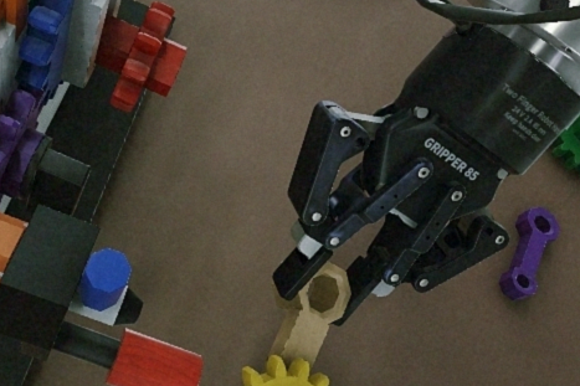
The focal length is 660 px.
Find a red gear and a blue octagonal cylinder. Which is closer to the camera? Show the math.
Red gear: pixel (147, 65), depth ≈ 31.3 cm
Blue octagonal cylinder: pixel (116, 274), depth ≈ 22.4 cm
Depths: 22.4 < 31.3
Closer to the camera: blue octagonal cylinder
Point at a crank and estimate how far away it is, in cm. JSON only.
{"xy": [131, 364], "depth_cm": 27.0}
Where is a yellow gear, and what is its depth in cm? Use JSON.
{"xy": [277, 385], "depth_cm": 33.2}
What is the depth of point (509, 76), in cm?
29.8
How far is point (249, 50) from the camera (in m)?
0.550
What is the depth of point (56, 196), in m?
0.294
